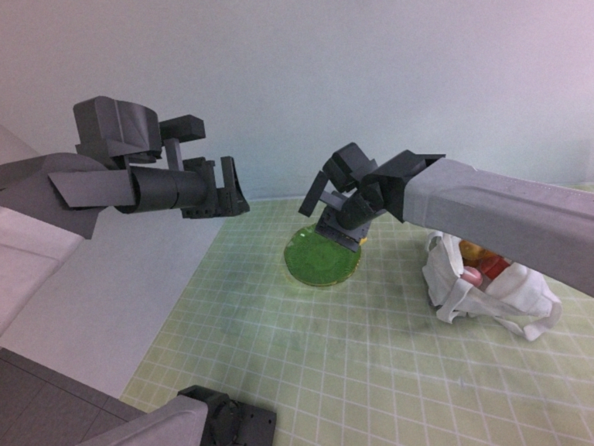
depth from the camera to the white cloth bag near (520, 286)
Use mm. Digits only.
361
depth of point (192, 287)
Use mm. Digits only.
650
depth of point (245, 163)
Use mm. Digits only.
769
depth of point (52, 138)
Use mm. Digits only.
876
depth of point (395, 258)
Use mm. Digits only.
555
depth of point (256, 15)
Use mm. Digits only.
443
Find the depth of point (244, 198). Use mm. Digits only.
382
